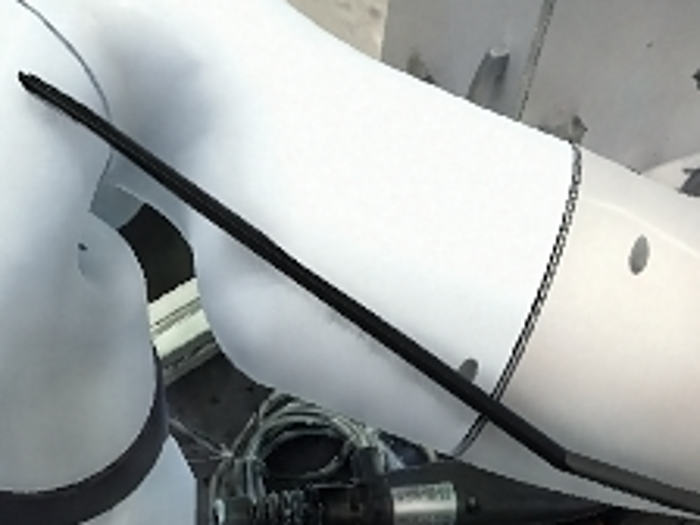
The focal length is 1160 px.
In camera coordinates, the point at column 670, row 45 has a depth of 45.8 inches.
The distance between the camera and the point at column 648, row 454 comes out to 13.7 inches.
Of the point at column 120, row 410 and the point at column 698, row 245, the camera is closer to the point at column 698, row 245.
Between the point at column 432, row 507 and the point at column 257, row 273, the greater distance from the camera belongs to the point at column 432, row 507.
